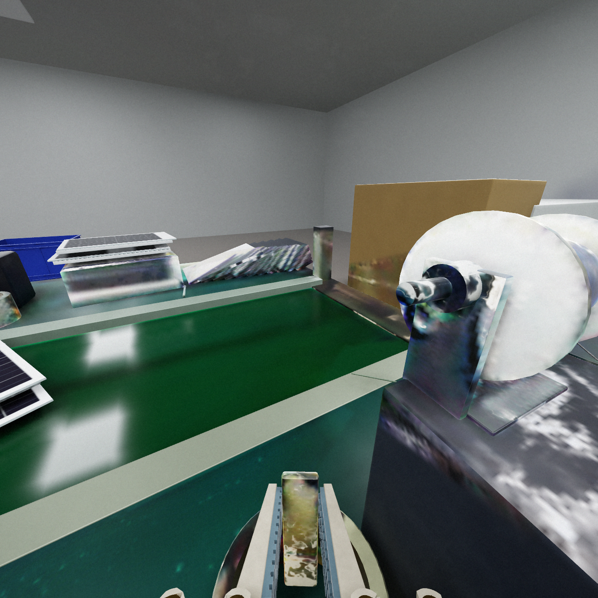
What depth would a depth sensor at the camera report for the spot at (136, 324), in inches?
22.5 inches
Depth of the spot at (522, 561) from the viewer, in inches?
2.9 inches
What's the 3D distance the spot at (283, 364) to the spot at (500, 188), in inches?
57.4 inches
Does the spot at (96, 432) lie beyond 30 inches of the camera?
No
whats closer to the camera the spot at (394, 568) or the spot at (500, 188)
The spot at (394, 568)
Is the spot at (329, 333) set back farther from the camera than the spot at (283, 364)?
Yes
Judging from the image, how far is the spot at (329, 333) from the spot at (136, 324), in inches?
17.3 inches
